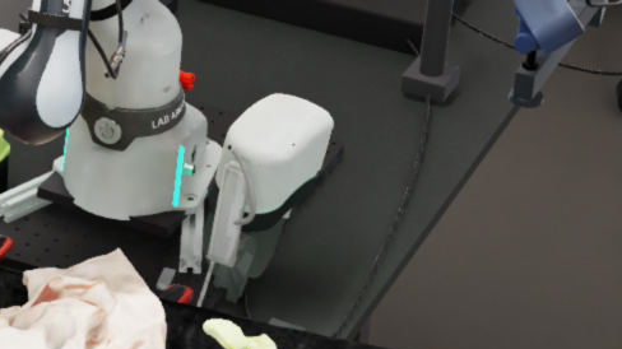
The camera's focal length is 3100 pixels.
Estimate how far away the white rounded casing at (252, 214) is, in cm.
355.3
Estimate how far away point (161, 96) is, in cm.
354.4
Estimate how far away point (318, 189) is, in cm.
378.4
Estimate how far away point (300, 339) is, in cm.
335.5
